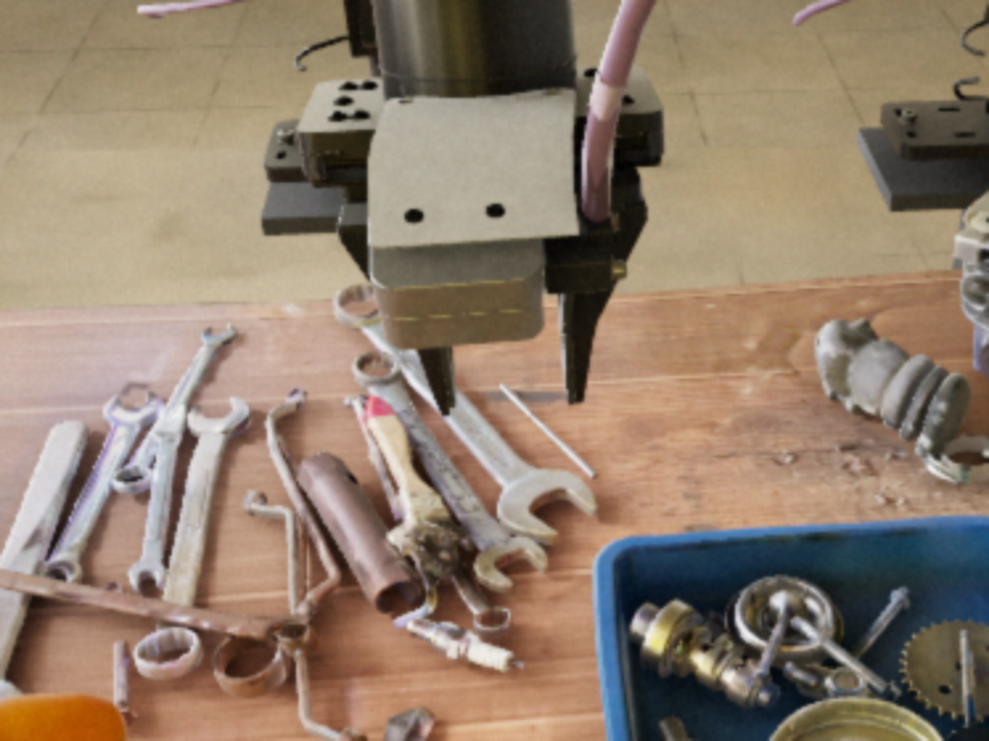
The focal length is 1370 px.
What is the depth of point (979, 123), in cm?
90.8
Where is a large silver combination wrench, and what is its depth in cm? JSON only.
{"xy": [477, 437], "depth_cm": 68.0}
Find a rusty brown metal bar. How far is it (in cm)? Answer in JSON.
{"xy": [133, 604], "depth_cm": 58.0}
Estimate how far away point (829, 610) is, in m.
0.575
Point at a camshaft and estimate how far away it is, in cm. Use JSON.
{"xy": [683, 633], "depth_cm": 55.3}
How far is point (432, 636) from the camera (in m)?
0.570
